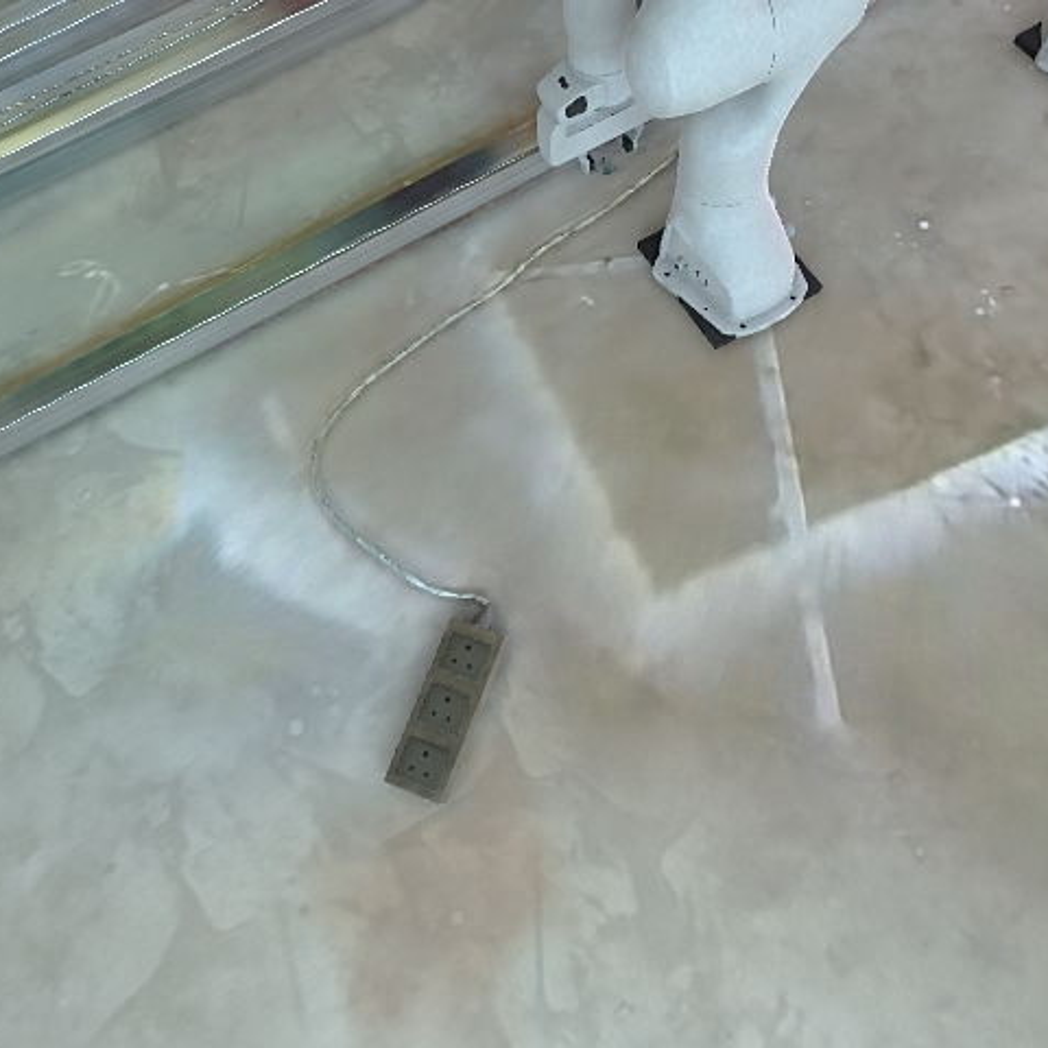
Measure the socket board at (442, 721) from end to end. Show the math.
Actual size: about 23.7 cm
Edge pixels: (413, 794), (490, 602)
Size in pixels = sqrt((490 - 413)^2 + (794 - 602)^2) = 207 px
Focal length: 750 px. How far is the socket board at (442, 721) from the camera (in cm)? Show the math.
Distance from the camera = focal length * actual size / size in pixels = 750 * 23.7 / 207 = 85.9 cm
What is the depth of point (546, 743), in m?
0.88
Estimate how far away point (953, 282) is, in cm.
101.3
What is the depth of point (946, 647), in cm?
86.7
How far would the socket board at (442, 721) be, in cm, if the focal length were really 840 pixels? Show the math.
Distance from the camera = focal length * actual size / size in pixels = 840 * 23.7 / 207 = 96.2 cm
